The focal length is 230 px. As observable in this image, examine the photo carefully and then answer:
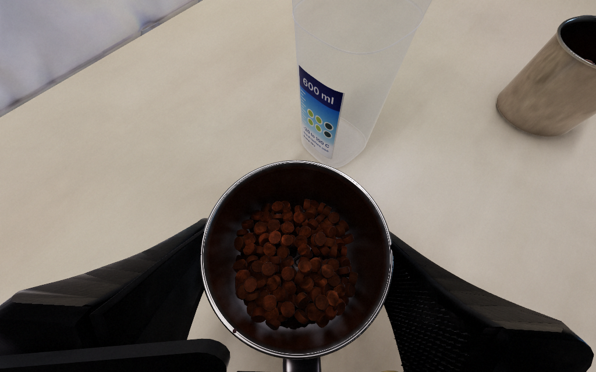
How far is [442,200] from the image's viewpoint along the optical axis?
0.222 m

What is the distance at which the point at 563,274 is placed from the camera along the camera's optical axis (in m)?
0.190

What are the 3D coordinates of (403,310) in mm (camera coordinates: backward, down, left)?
(-89, 48, -40)

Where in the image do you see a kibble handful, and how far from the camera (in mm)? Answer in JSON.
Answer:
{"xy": [253, 279], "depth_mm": 121}

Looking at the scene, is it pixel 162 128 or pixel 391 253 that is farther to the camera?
pixel 162 128

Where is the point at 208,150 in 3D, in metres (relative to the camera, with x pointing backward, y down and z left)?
(-0.255, -0.039, 0.099)

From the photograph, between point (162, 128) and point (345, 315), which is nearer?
point (345, 315)

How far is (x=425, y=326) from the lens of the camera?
0.073 metres

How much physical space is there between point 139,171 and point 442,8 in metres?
0.495

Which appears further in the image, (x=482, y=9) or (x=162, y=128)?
(x=482, y=9)

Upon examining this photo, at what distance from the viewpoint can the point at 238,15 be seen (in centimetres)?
37.4

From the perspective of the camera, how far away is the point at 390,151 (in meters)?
0.248

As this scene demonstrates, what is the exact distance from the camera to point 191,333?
17.8 cm

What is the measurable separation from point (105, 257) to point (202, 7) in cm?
40.5

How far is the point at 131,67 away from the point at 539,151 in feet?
1.671

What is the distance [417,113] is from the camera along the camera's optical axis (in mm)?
271

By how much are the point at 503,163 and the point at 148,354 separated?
31.4cm

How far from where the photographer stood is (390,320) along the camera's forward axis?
0.317 ft
